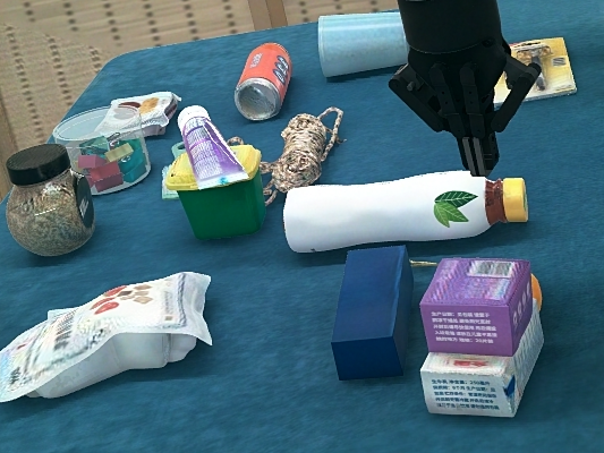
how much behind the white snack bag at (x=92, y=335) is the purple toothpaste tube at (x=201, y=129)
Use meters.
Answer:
0.22 m
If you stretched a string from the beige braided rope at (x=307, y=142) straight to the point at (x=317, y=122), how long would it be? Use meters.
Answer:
0.06 m
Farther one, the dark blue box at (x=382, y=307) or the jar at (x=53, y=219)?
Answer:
The jar
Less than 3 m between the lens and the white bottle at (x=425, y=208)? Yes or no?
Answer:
Yes
